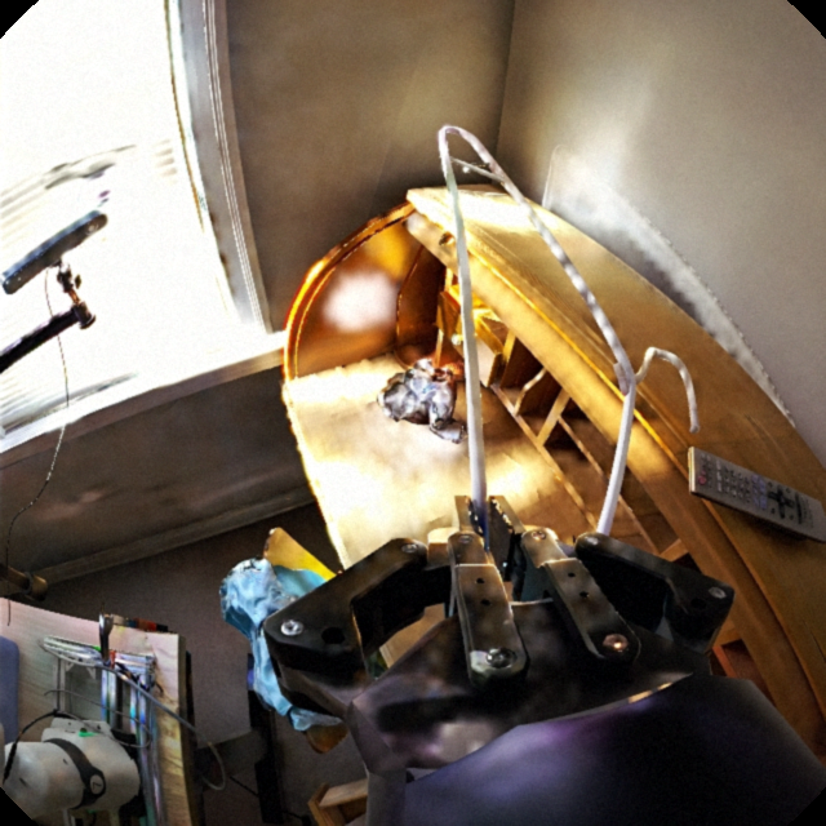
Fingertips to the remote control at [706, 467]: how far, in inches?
10.3 inches
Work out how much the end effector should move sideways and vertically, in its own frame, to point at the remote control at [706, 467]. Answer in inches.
9.4 inches to the right and 1.0 inches down
